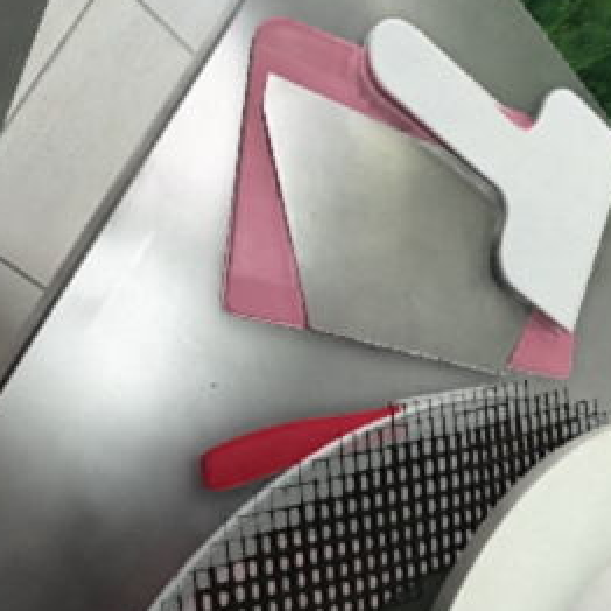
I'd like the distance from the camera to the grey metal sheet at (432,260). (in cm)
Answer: 30.9 centimetres
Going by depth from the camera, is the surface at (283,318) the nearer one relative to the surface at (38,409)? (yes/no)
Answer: no
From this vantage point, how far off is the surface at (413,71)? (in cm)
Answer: 31.0 centimetres
